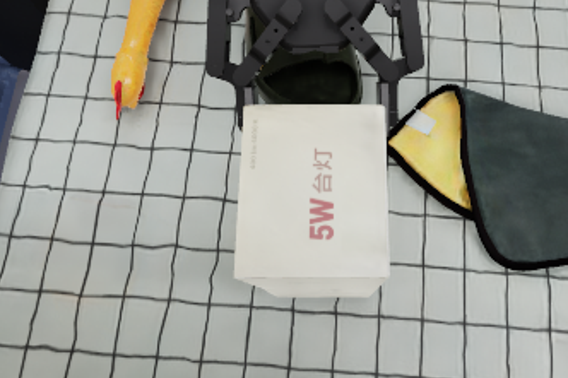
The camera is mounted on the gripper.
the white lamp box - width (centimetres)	8.3
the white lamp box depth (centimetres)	29.4
